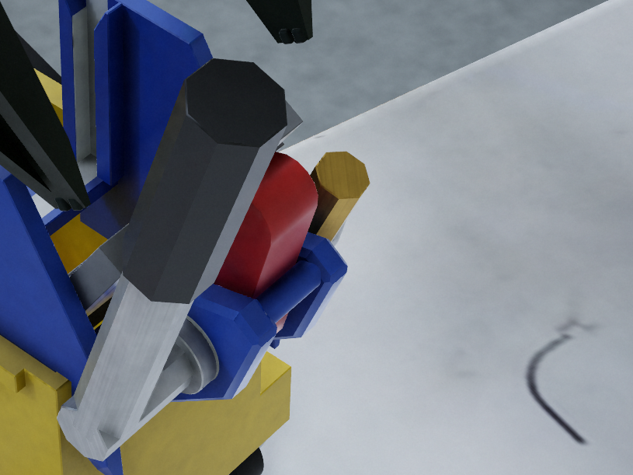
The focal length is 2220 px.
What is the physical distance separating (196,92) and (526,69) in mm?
401

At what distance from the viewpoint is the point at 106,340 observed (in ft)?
1.465

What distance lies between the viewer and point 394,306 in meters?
0.689

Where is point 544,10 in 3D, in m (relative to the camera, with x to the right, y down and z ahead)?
(0.203, -0.202, 1.977)

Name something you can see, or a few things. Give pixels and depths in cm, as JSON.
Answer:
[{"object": "lever", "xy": [154, 366], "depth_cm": 45.1}]

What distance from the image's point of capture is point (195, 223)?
40.0 centimetres

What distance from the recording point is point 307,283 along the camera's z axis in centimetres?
48.8

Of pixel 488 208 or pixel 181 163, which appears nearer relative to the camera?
pixel 181 163

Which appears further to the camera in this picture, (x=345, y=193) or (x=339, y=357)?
(x=339, y=357)

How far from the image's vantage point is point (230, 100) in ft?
1.258

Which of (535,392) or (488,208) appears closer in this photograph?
(535,392)

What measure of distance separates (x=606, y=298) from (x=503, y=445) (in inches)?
2.77

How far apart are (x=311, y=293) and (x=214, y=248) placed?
3.59 inches

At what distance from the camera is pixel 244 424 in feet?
1.940

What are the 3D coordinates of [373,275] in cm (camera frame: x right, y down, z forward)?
(1.8, 1.2, 69.9)

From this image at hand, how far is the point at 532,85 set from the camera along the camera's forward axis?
2.510 ft

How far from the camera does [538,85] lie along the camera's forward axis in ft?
2.511

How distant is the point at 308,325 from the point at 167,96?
0.066m
